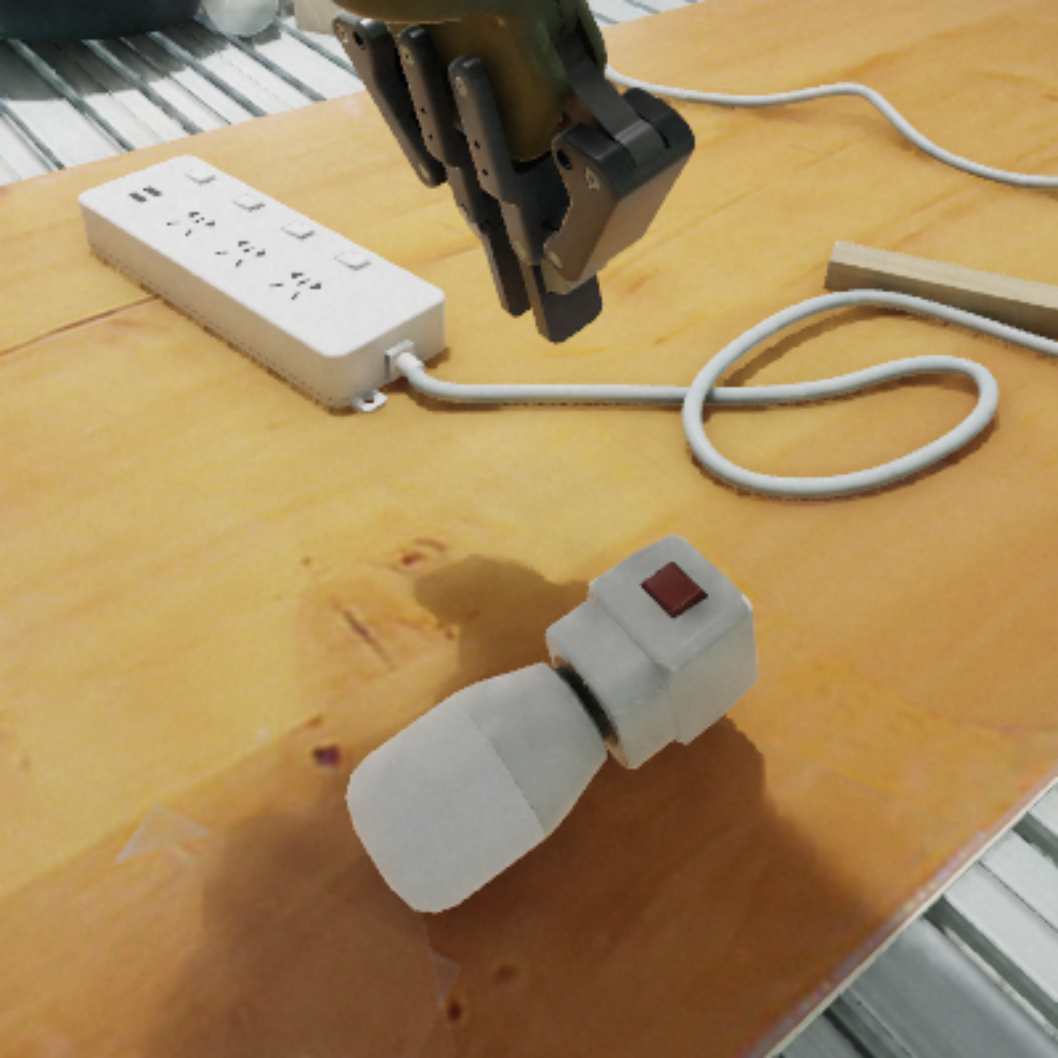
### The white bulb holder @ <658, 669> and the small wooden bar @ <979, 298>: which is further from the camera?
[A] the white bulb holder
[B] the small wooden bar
[B]

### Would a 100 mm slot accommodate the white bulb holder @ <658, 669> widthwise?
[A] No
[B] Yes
[B]

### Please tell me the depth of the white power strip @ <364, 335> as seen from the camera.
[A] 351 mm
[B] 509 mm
[B]

